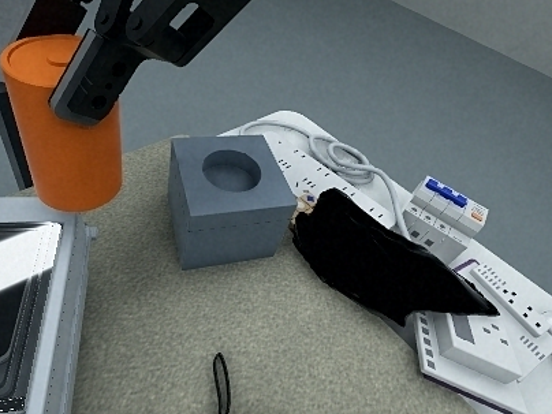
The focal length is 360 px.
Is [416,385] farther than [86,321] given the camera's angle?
Yes

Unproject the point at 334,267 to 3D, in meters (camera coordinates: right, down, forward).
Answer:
(0.051, 0.053, 0.345)

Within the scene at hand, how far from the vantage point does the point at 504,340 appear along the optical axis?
0.340 m

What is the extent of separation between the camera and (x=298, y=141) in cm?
57.4

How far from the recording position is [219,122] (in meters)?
1.724

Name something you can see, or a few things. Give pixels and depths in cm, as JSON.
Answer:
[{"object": "grey block", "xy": [220, 205], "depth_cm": 28.0}, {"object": "black bag", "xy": [349, 242], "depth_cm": 33.4}]

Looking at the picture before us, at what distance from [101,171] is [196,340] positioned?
16.8cm

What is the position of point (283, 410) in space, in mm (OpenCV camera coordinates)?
(3, 146, 278)

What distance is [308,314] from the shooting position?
0.332 meters

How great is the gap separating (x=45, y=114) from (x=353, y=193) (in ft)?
1.279

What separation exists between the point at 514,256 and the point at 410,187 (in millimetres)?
476

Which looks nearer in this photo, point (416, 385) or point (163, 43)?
point (163, 43)

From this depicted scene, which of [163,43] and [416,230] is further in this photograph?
[416,230]

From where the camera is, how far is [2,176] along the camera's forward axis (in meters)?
1.192

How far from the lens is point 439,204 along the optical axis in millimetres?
461

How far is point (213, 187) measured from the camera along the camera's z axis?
290 mm

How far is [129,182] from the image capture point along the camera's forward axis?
0.370 m

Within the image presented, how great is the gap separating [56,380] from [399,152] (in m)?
1.958
